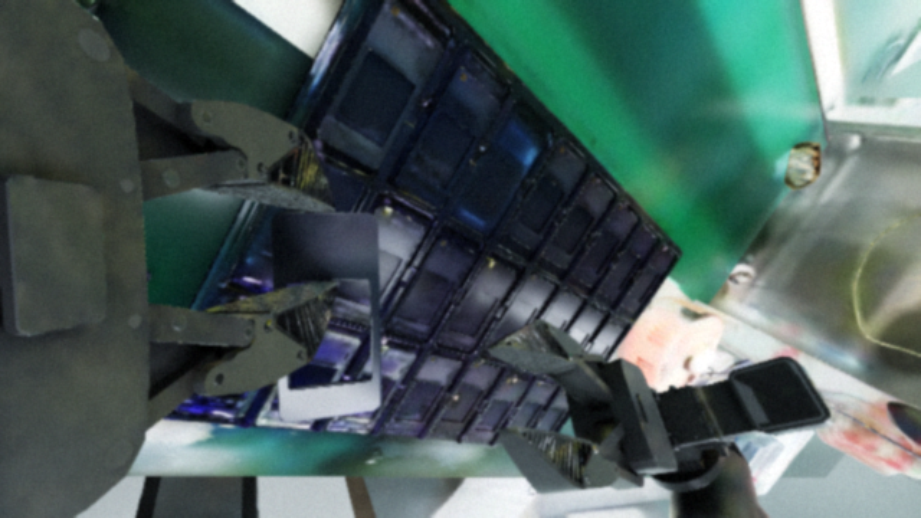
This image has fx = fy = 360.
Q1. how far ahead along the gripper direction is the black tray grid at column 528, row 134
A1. Roughly 17.0 cm.

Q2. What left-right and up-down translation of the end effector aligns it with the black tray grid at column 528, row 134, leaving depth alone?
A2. 11.9 cm right, then 10.6 cm up.

